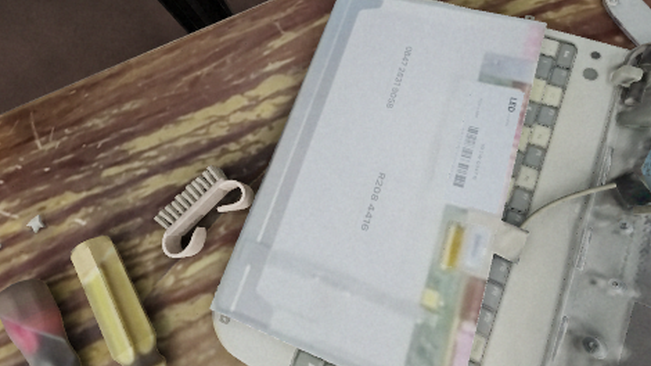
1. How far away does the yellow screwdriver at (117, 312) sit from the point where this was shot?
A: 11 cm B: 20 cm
B
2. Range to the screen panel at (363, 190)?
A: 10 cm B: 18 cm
B
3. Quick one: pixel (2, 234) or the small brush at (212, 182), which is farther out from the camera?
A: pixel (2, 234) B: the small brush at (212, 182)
A
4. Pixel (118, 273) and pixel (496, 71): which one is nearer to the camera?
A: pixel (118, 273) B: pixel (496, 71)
B
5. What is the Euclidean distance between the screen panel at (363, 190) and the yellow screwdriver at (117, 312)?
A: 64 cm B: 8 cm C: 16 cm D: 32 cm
C
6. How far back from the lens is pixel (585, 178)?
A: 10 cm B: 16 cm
B
